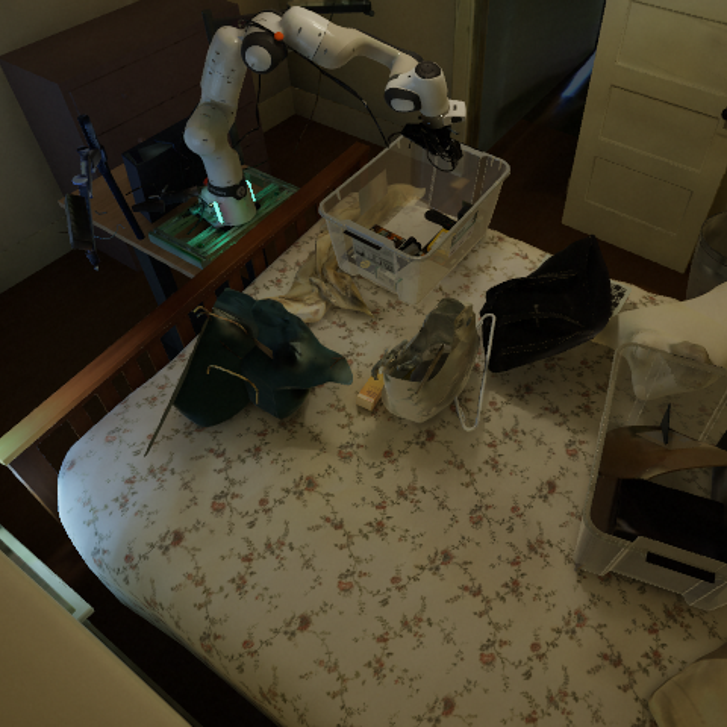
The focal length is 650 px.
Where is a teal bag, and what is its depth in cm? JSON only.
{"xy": [250, 329], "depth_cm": 160.1}
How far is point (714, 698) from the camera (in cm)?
123.7
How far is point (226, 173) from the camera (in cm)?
204.2
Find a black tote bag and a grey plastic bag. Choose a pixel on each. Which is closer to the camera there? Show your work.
Black tote bag: pixel (568, 303), depth ≈ 187.1 cm
Grey plastic bag: pixel (433, 382), depth ≈ 165.9 cm
Compare the depths: 165.9 < 187.1
Closer: grey plastic bag
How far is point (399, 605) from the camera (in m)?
1.455
